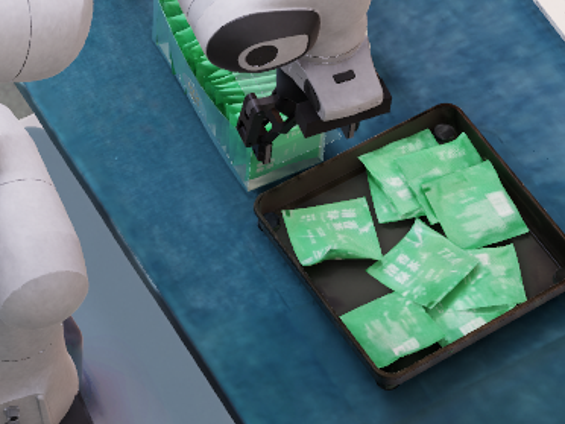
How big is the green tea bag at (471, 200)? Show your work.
Real size ≈ 9.3 cm
Endpoints: (457, 171), (492, 242)
Size in pixels = sqrt((492 - 457)^2 + (242 - 171)^2) = 79 px
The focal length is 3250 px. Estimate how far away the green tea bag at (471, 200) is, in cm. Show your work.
Distance from the camera = focal length * real size / size in pixels = 3250 * 9.3 / 79 = 382.6 cm
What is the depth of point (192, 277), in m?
3.603
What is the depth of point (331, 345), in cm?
354.3
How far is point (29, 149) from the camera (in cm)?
324.0
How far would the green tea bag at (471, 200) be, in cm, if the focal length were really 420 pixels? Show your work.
Distance from the camera = focal length * real size / size in pixels = 420 * 9.3 / 79 = 49.4 cm
